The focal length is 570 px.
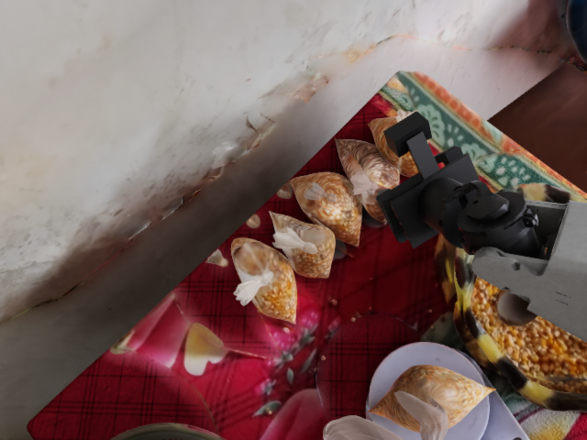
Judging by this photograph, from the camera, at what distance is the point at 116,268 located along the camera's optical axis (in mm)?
1043

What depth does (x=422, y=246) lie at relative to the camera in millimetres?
802

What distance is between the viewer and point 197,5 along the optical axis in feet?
2.242

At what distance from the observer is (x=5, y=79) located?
608mm

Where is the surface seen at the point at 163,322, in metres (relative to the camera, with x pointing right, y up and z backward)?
(-0.187, -0.147, -0.822)

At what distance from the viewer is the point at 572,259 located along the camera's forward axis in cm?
45.6

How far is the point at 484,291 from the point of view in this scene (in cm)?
72.7

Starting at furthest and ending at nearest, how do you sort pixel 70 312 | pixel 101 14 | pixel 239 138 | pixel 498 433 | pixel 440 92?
1. pixel 70 312
2. pixel 239 138
3. pixel 440 92
4. pixel 498 433
5. pixel 101 14

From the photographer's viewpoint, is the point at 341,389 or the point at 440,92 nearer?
the point at 341,389

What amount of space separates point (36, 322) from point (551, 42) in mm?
1358

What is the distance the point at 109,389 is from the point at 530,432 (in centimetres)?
55.7

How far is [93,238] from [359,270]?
0.437m

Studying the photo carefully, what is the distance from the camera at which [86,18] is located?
0.609 metres

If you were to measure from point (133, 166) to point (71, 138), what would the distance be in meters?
0.127

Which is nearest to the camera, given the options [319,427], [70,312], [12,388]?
[319,427]

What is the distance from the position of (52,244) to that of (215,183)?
288mm

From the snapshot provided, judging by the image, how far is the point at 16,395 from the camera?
1.207 meters

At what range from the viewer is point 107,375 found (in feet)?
2.640

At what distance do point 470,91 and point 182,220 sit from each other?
2.539ft

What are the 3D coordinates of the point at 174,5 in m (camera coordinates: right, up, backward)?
(-0.138, 0.249, -0.663)

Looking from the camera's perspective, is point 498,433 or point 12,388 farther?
point 12,388

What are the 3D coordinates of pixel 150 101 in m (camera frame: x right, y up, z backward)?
(-0.190, 0.158, -0.761)

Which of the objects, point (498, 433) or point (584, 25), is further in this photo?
point (584, 25)
